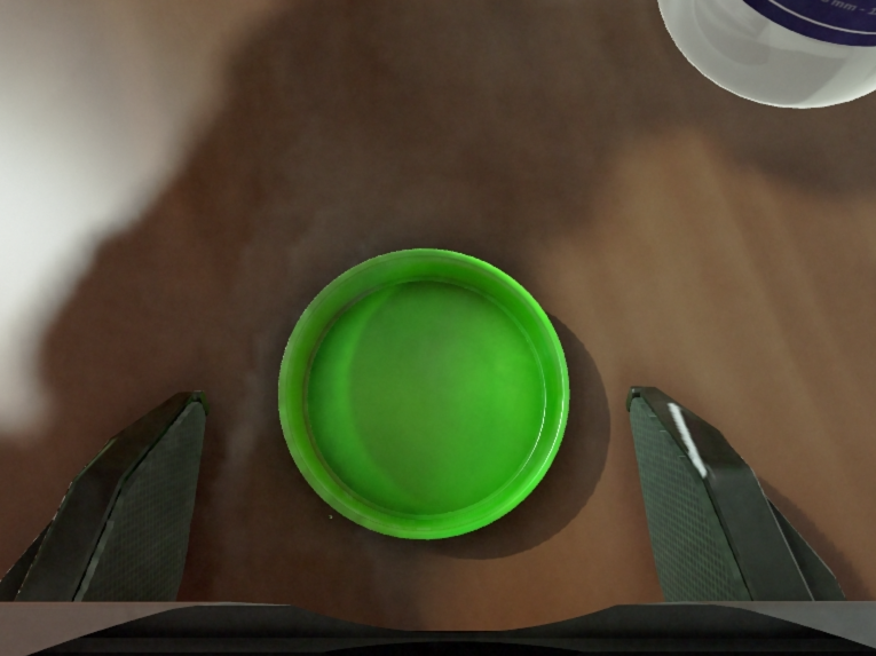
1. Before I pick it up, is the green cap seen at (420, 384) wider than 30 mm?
yes
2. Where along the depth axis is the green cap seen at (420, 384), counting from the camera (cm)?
I'd say 13.4 cm.
